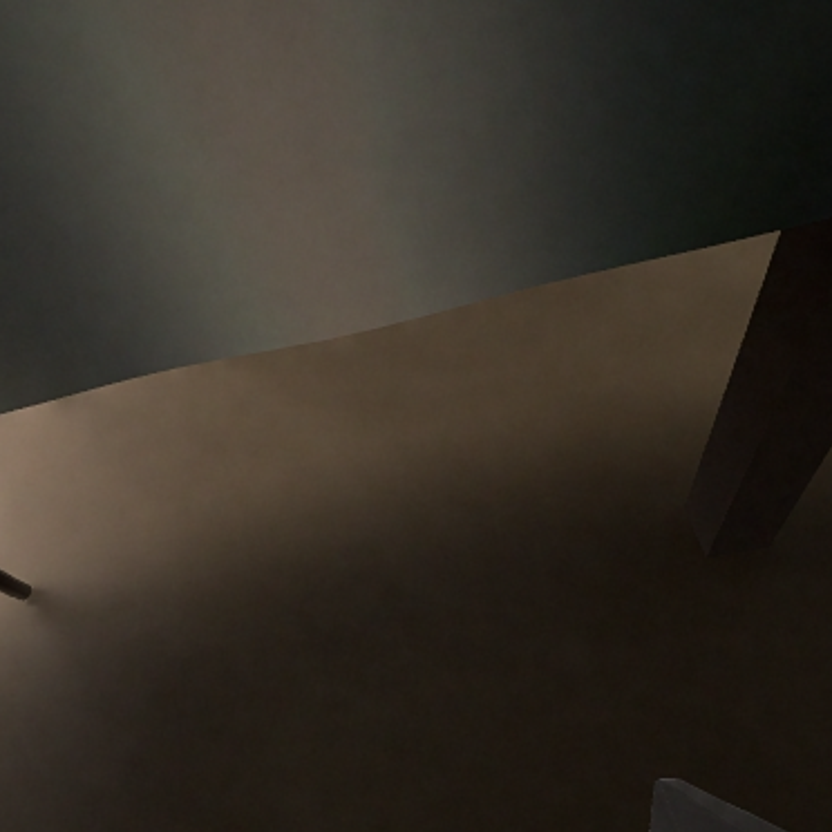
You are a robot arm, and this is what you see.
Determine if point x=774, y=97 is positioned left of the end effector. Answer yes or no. No
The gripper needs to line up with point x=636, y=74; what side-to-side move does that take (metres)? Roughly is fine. 0.10 to the right
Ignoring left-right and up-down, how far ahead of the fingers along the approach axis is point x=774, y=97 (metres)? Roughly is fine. 0.16
